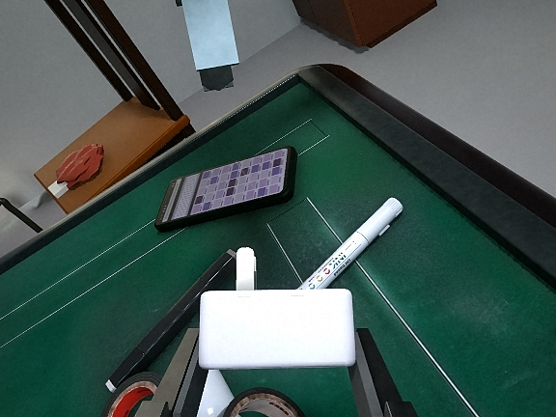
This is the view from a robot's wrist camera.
- measured depth of the smartphone at column 251, row 180 (centimeters): 45.8
- the white charger at column 318, row 325 distance from viewpoint (centimeters): 13.8
- greater camera distance (the black marker at column 152, row 339, the surface at column 176, row 137): surface at column 176, row 137
